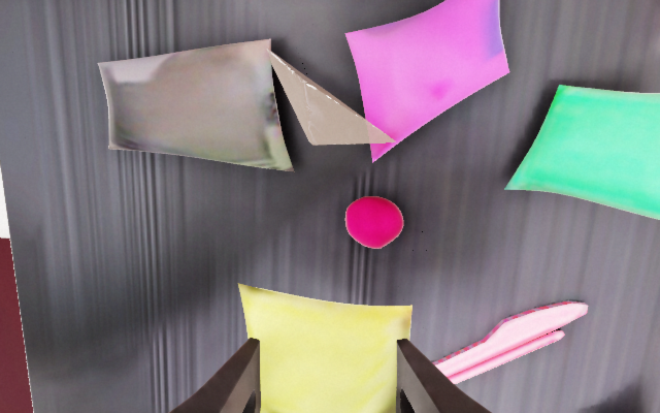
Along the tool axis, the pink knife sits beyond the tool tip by 2.5 in.
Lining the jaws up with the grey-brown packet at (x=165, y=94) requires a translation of 2.6 in to the left and 2.7 in up.
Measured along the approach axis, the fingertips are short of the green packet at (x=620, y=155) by 1.7 in.
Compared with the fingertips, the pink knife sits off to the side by 3.4 in to the right.
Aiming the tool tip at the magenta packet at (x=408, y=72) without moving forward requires 1.3 in to the right and 3.0 in up.
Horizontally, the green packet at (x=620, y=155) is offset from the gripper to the right.
